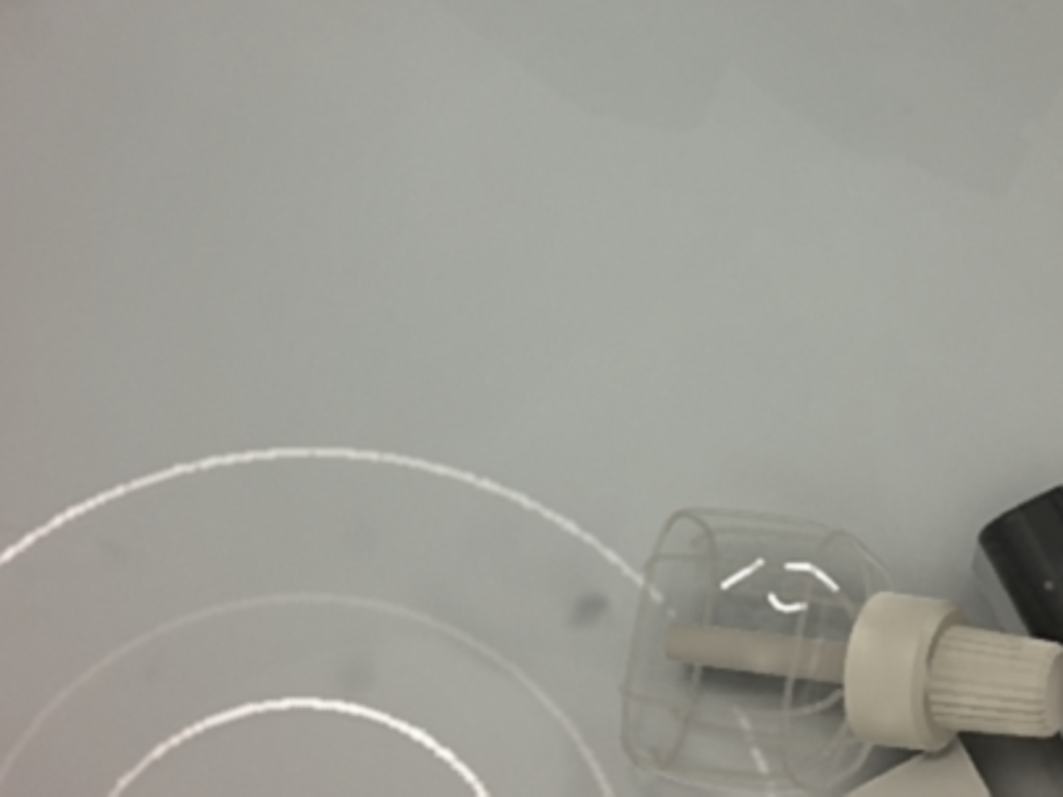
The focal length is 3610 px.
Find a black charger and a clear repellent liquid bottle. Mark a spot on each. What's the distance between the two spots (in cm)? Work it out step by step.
Black charger: at (1035, 587), depth ≈ 59.7 cm
Clear repellent liquid bottle: at (722, 679), depth ≈ 59.7 cm
Gap across the image ≈ 5.4 cm
Depth gap = 59.7 − 59.7 = 0.0 cm
Straight-line distance = √(gap across the image² + depth gap²) = √(5.4² + 0.0²) = 5.4 cm
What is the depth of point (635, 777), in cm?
62.4
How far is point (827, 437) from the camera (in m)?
0.641
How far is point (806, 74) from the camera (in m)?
0.662
